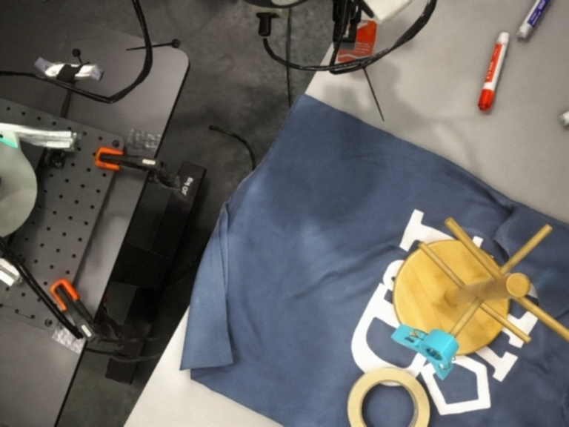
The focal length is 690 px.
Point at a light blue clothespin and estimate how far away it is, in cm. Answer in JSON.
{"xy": [449, 349], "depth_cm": 72.8}
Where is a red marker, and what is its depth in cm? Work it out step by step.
Pixel: (493, 75)
Edge pixels: (488, 88), (505, 32)
Apparent span = √((505 - 488)² + (88 - 32)²) = 59 px
Real span ≈ 9.2 cm
Distance from the camera = focal length × real span / apparent span = 690 × 9.2 / 59 = 107.6 cm
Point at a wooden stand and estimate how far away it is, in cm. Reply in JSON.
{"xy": [439, 290], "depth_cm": 98.5}
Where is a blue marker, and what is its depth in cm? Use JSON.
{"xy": [541, 6], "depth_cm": 103.8}
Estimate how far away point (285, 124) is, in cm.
104.6
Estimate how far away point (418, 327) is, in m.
0.979
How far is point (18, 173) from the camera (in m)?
0.967
